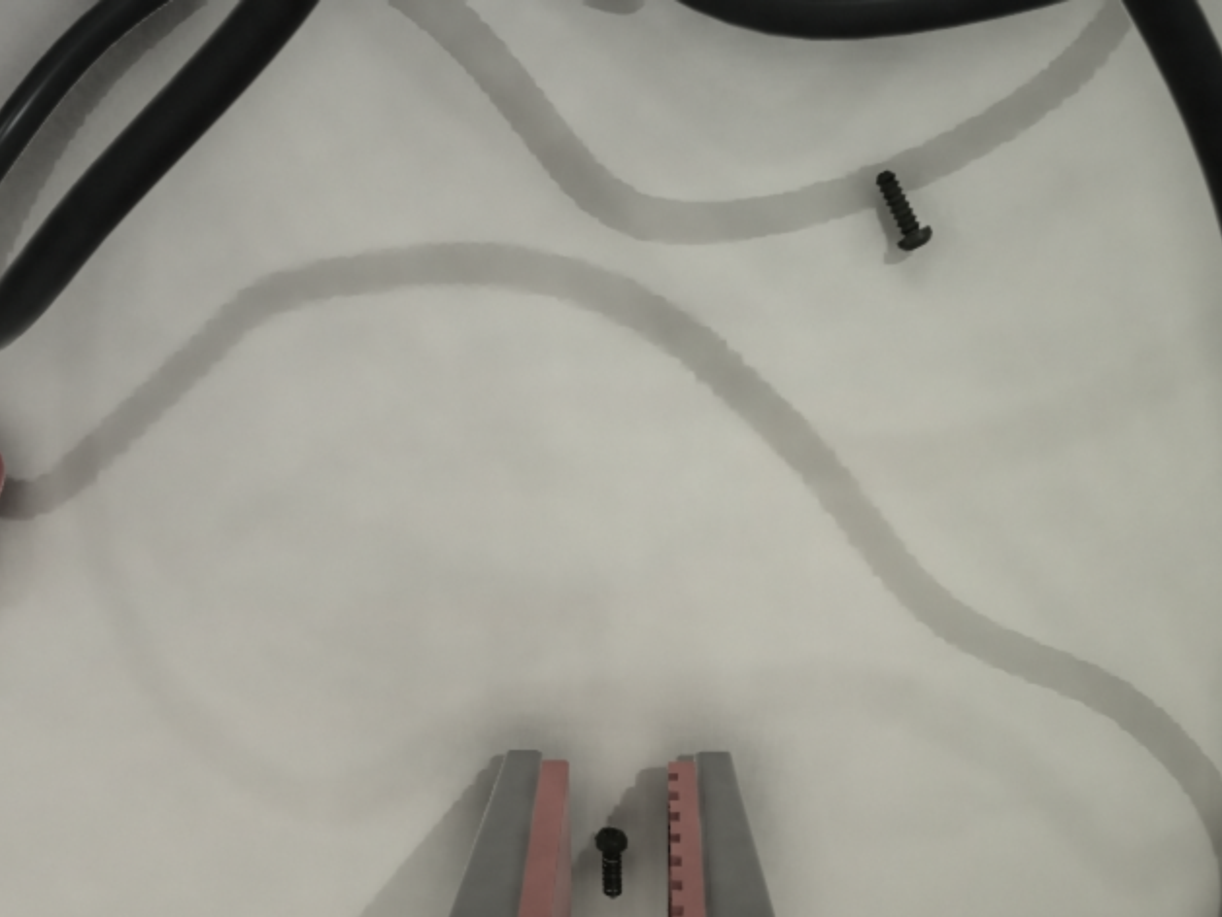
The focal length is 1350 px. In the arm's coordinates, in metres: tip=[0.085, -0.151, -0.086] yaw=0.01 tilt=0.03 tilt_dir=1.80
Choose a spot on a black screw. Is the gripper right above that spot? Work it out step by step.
Black screw: at (611, 836)
Where the gripper would land: (620, 807)
Error right in the image ≈ -0.001 m
Error up in the image ≈ -0.002 m
Image right, in the arm's axes = (cos(yaw), sin(yaw)) = (cos(0.01), sin(0.01)) = (1.000, 0.010)
Image up, in the arm's axes = (-sin(yaw), cos(yaw)) = (-0.010, 1.000)
Move = error right · image right + error up · image up = -0.001 · (1.000, 0.010) + (-0.002) · (-0.010, 1.000) = (-0.001, -0.002) m
Target = tip + move = (0.085, -0.151) + (-0.001, -0.002) = (0.084, -0.153) m
Distance to move = √((-0.001)² + (-0.002)²) = 0.002 m
Lined up (within 0.02 m)? 0.002 < 0.02, so yes
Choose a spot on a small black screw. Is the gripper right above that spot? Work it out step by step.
Small black screw: at (910, 232)
Where the gripper would land: (620, 807)
Error right in the image ≈ 0.031 m
Error up in the image ≈ 0.069 m
Image right, in the arm's axes = (cos(yaw), sin(yaw)) = (cos(0.01), sin(0.01)) = (1.000, 0.010)
Image up, in the arm's axes = (-sin(yaw), cos(yaw)) = (-0.010, 1.000)
Move = error right · image right + error up · image up = 0.031 · (1.000, 0.010) + 0.069 · (-0.010, 1.000) = (0.030, 0.069) m
Target = tip + move = (0.085, -0.151) + (0.030, 0.069) = (0.115, -0.082) m
Distance to move = √(0.030² + 0.069²) = 0.075 m
Lined up (within 0.02 m)? 0.075 ≥ 0.02, so no
